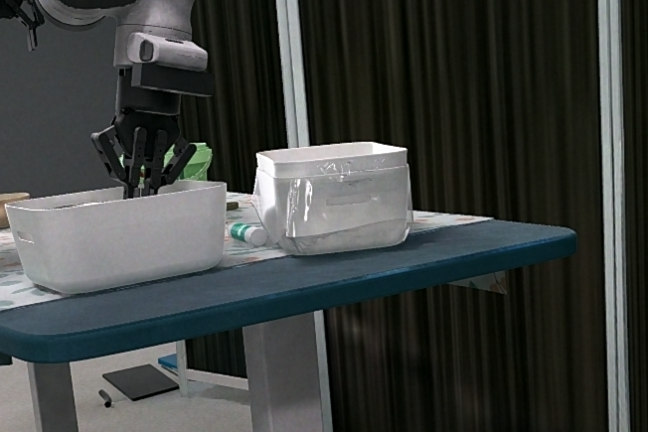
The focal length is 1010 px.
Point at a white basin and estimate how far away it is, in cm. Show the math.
Pixel: (115, 240)
Endpoints: (18, 251), (225, 222)
Size in pixels = √((225 - 18)² + (251 - 222)²) = 209 px
Actual size ≈ 23.9 cm
Distance from the camera = focal length × actual size / size in pixels = 1010 × 23.9 / 209 = 115.5 cm
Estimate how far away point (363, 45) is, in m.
2.02
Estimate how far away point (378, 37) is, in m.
1.99
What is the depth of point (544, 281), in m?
1.91
